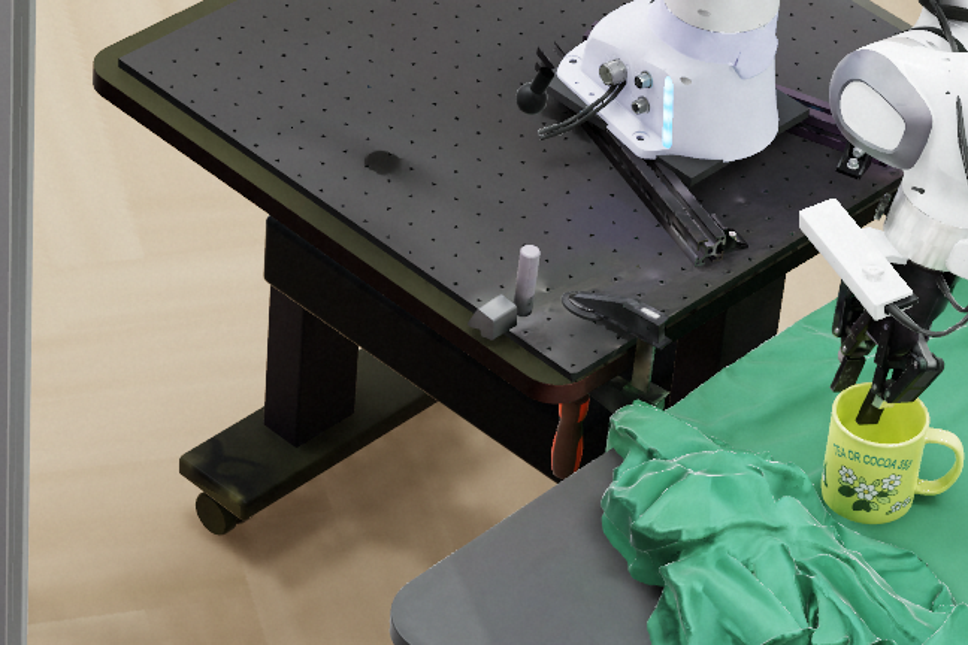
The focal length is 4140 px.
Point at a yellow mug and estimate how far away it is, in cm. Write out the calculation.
Pixel: (856, 490)
Opposite edges: (826, 446), (961, 467)
Span in the image = √((961 − 826)² + (467 − 446)²) = 137 px
Physical span ≈ 12.2 cm
Distance = focal length × physical span / span in the image = 4140 × 12.2 / 137 = 368.7 cm
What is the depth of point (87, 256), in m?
5.004
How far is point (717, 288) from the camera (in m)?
3.843
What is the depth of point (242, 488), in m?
4.570
